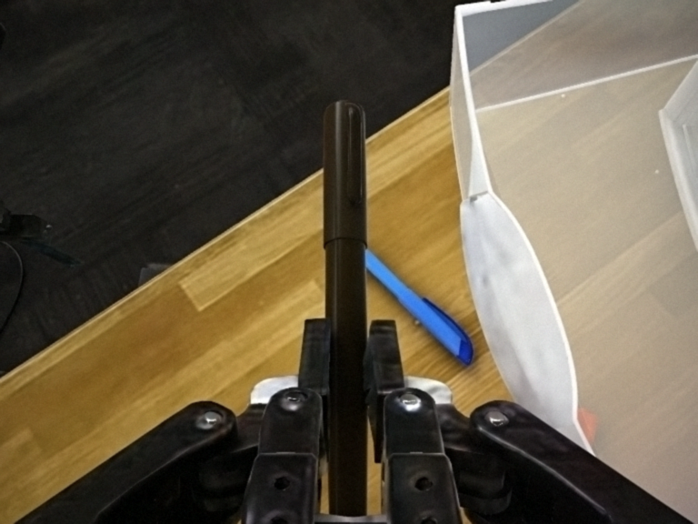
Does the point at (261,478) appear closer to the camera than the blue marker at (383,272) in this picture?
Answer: yes
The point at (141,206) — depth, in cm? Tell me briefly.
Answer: The point at (141,206) has a depth from the camera of 131.4cm.
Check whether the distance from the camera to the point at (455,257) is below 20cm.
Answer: no
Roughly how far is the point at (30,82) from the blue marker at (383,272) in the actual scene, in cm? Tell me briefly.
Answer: The straight-line distance between the point at (30,82) and the blue marker at (383,272) is 132.4cm.
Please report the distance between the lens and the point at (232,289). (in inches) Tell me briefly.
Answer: Along the camera's viewing axis, the point at (232,289) is 17.2in out.
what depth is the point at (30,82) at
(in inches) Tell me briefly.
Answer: Looking through the camera, the point at (30,82) is about 56.6in away.
